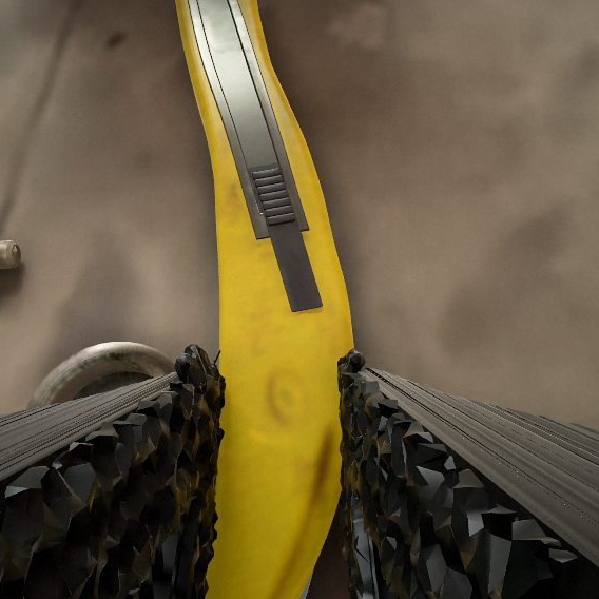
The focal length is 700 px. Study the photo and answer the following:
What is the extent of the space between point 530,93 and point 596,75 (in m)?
0.013

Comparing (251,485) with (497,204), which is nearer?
(251,485)

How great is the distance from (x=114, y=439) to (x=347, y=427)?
4.1 cm

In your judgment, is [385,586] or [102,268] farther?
[102,268]

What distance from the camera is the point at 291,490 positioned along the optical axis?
0.302 feet

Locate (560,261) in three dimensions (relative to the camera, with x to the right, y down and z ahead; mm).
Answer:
(44, -7, 120)

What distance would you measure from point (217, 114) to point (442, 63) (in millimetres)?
50

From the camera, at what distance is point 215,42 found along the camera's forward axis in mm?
117

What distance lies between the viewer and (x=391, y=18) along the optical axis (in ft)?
0.463

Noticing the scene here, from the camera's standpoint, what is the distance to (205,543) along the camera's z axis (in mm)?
83

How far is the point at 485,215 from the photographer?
12.3 centimetres

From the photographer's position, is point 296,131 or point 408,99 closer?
point 296,131

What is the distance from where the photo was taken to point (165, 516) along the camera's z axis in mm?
63

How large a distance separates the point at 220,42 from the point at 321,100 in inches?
0.98

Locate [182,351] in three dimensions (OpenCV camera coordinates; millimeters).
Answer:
(-19, 9, 117)

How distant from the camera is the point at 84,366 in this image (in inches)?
4.28

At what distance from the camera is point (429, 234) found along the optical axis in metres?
0.123

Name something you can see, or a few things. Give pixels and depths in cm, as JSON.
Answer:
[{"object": "yellow utility knife", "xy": [297, 359], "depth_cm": 9.9}]
